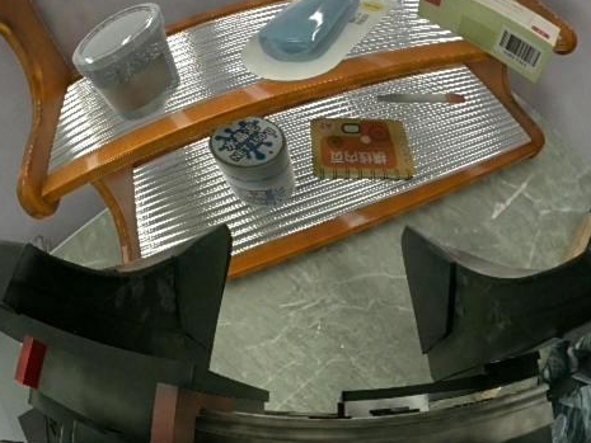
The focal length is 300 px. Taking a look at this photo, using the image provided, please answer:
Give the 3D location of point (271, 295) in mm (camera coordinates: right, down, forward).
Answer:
(-23, 67, 270)

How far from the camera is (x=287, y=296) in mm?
268

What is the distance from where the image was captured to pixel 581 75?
0.774 ft

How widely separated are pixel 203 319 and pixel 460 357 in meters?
0.098

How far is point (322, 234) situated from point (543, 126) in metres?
0.375

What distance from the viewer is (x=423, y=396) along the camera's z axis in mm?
64

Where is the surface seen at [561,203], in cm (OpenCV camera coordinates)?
(33.0, -1.4, 27.1)

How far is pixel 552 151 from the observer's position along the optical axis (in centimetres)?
30.1

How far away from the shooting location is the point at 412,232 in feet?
0.418

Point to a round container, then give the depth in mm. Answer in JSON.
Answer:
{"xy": [146, 94], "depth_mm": 145}

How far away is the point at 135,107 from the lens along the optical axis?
0.148 metres

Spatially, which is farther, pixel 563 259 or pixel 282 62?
pixel 563 259

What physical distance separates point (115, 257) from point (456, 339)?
334mm

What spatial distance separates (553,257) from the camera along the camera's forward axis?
24.8 centimetres

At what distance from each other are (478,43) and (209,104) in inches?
7.55

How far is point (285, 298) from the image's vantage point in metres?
0.267

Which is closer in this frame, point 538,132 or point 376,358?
point 376,358

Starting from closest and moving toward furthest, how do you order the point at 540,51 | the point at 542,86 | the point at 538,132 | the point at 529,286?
the point at 529,286 < the point at 540,51 < the point at 538,132 < the point at 542,86

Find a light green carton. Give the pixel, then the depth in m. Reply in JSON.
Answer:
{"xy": [486, 9], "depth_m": 0.137}
